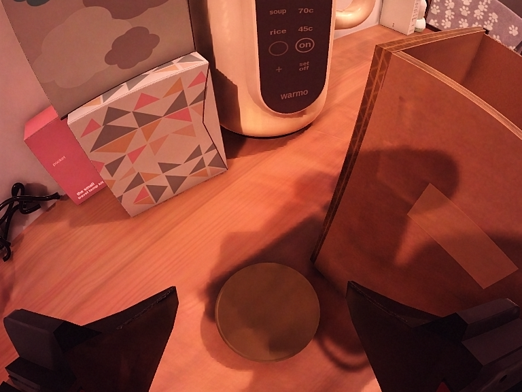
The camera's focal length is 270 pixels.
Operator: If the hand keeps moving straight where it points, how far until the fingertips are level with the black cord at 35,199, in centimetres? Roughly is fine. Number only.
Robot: 10
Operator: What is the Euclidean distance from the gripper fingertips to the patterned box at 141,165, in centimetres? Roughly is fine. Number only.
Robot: 15
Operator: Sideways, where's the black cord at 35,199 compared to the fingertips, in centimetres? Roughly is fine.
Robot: 25 to the left
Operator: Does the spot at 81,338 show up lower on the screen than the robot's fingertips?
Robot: yes
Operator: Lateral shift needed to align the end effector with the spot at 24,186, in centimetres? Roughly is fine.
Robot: 26 to the left
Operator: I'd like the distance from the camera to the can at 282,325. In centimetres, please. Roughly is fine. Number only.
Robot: 15
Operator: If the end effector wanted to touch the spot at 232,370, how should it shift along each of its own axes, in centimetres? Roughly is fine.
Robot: 2 to the left, 8 down and 2 forward
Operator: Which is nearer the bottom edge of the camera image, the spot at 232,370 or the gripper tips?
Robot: the spot at 232,370
